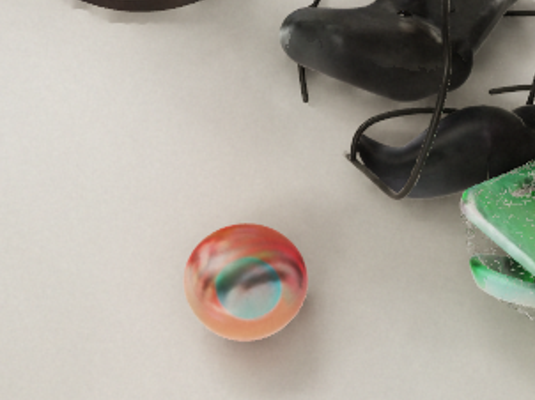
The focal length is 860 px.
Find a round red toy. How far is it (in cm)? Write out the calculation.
Pixel: (234, 292)
Endpoints: (191, 309), (300, 254)
Apparent size = √((300 - 191)² + (309 - 254)²) = 122 px
Physical size ≈ 5.9 cm
Distance = focal length · physical size / apparent size = 860 · 5.9 / 122 = 41.6 cm
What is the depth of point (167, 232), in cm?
47.1
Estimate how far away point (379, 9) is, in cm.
49.0
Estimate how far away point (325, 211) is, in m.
0.48
